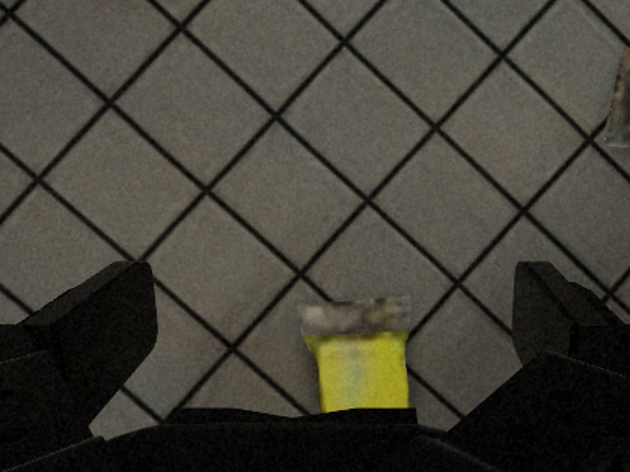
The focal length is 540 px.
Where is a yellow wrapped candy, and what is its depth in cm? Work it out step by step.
Position in the image: (374, 370)
Edges: (313, 358), (405, 350)
Size in pixels = sqrt((405 - 313)^2 + (358 - 350)^2) = 92 px
Physical size: about 3.4 cm
Distance from the camera = focal length * physical size / size in pixels = 540 * 3.4 / 92 = 20.0 cm
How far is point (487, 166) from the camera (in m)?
0.211
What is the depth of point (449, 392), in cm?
21.3
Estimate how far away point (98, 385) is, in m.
0.103
